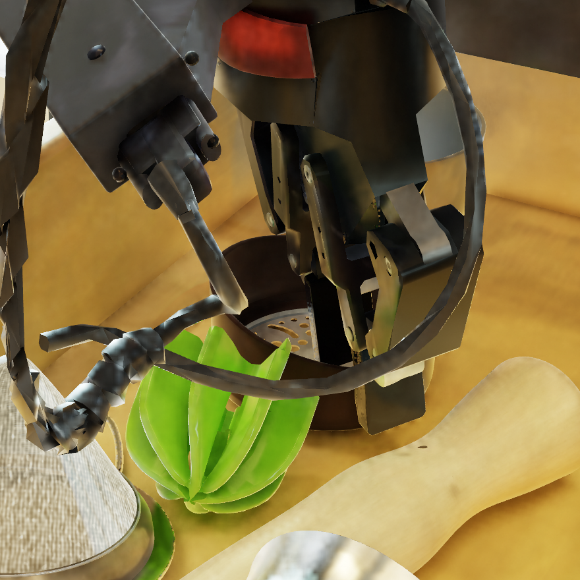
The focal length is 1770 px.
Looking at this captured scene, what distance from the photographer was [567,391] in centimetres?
57.5

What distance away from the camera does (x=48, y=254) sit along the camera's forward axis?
2.068ft

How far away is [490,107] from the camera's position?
0.767m

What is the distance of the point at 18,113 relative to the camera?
0.287 meters

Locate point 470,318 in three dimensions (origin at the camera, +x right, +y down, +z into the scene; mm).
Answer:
(70, 11, 691)

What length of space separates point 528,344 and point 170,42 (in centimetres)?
28.1

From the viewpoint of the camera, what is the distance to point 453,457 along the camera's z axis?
0.546 m

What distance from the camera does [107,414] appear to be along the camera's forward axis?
0.382 meters

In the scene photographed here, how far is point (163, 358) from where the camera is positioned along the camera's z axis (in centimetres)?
42.1

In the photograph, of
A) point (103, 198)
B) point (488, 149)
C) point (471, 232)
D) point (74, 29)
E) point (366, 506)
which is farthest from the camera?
point (488, 149)

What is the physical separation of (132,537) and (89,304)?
0.152 m

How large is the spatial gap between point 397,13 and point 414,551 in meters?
0.157

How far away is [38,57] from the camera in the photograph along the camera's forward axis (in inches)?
11.07

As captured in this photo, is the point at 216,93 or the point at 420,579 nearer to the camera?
the point at 420,579

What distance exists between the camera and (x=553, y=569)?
55.8 cm

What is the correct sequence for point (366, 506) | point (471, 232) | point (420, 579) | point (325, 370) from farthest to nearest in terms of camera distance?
point (325, 370), point (420, 579), point (366, 506), point (471, 232)

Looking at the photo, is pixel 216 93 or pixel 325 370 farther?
pixel 216 93

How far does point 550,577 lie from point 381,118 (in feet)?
0.513

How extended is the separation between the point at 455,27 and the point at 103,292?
0.168m

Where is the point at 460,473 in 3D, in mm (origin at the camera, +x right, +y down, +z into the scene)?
(52, 56, 544)

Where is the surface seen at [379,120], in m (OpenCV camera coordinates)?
(0.026, -0.048, 0.508)

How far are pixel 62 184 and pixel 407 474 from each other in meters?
0.176

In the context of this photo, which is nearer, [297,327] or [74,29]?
[74,29]
